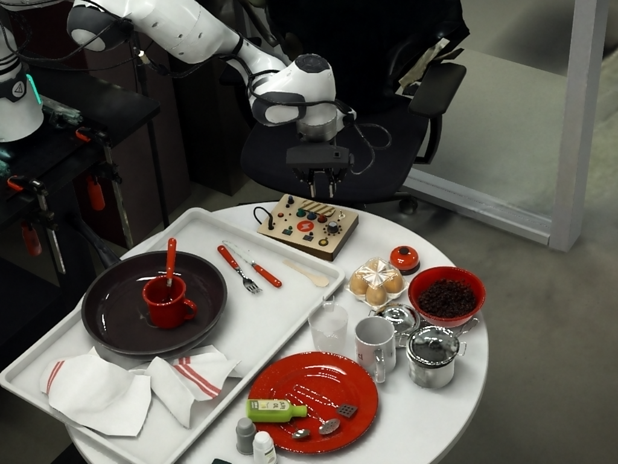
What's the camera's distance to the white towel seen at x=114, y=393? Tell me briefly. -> Its depth is about 2.22 meters.
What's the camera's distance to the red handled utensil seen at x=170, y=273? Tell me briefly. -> Its depth is about 2.40 meters.
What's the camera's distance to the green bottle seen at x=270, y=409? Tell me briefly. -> Its depth is about 2.17 meters.
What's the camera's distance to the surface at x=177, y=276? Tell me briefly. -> Its depth is about 2.52 meters.
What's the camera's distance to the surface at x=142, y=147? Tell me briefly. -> Its depth is about 3.57 meters.
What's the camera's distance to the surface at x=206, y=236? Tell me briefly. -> Its depth is about 2.63 meters.
